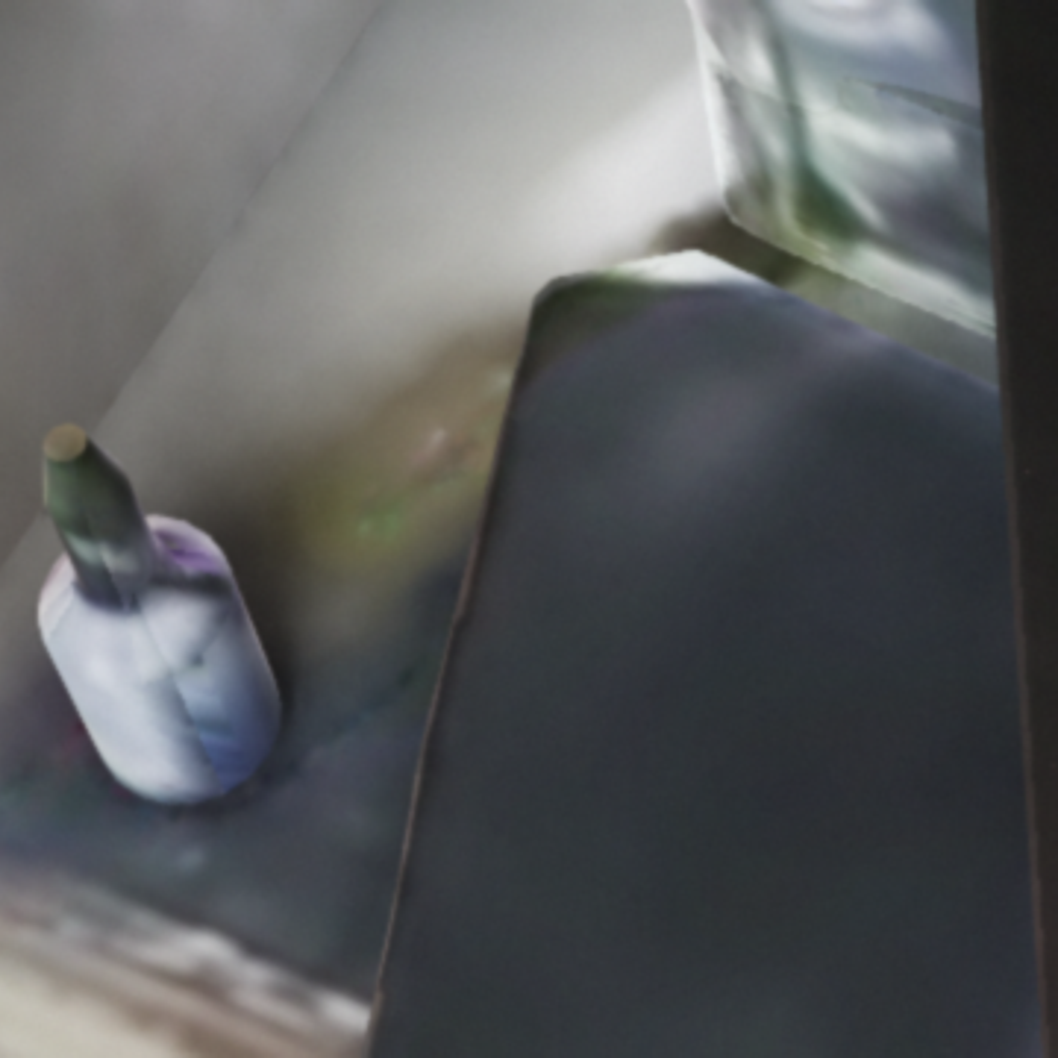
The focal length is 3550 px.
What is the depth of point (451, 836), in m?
0.32
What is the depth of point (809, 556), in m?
0.33
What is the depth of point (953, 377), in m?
0.34
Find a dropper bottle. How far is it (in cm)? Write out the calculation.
Location: (186, 709)
Opposite edges: (47, 647), (231, 573)
Apparent size = √((231 - 47)² + (647 - 573)²) = 198 px
Real size ≈ 1.9 cm
Distance from the camera = focal length × real size / apparent size = 3550 × 1.9 / 198 = 34.1 cm
